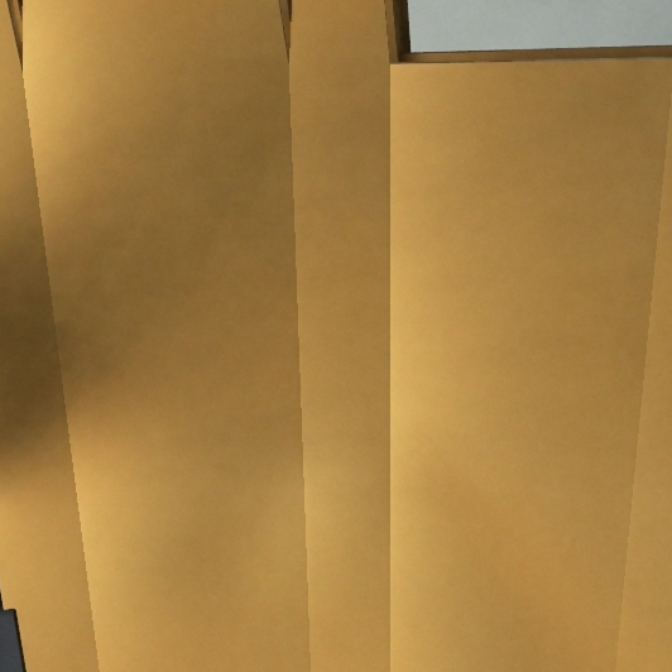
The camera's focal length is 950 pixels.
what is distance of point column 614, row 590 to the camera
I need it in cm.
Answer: 11.1 centimeters
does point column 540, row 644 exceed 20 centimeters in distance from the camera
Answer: no
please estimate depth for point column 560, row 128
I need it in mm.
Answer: 95 millimeters
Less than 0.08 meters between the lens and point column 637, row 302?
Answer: no
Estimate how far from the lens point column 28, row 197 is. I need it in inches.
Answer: 3.8 inches
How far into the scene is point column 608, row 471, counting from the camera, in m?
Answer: 0.107 meters
